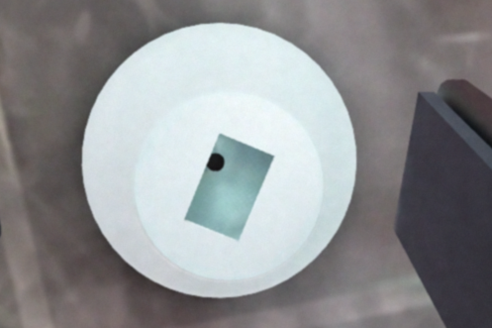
(1) Jaw opening for the white plastic bulb housing?
1. 10 cm 2. 5 cm 3. 3 cm 4. 17 cm
Solution: 2.
